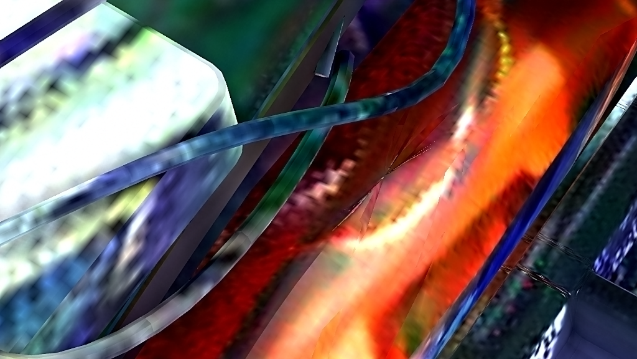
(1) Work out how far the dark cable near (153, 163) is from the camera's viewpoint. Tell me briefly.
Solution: 55.4 centimeters.
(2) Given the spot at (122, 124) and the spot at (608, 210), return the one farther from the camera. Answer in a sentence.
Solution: The spot at (608, 210), it's more distant.
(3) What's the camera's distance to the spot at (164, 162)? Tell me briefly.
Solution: Maybe 55.5 centimeters.
